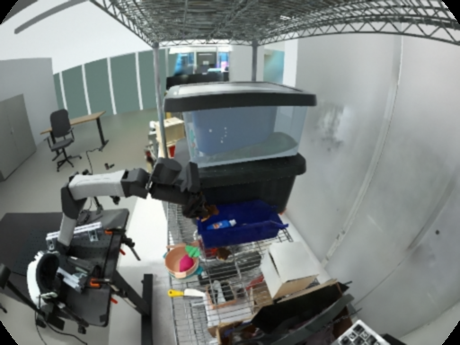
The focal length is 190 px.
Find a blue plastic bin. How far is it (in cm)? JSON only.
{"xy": [252, 214], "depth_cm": 80.5}
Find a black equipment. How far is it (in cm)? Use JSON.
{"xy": [282, 317], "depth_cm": 27.1}
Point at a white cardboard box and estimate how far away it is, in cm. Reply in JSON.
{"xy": [292, 257], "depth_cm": 52.3}
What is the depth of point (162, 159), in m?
0.472
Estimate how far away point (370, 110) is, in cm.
79.3
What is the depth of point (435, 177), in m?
0.473
